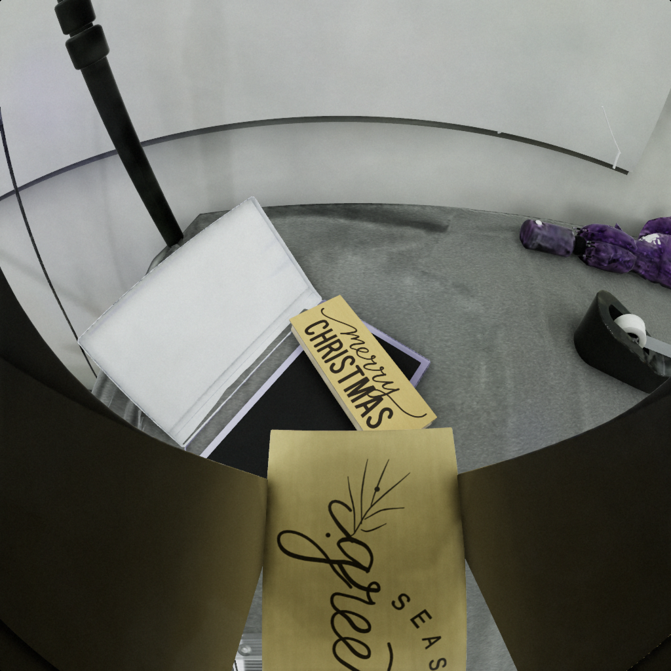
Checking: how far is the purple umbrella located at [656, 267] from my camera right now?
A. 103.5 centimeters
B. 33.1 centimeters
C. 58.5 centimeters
B
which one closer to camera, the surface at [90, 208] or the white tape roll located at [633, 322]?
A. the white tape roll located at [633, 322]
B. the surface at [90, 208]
A
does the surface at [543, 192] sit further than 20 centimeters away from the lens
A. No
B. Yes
B
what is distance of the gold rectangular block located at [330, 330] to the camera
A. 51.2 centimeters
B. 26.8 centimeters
B
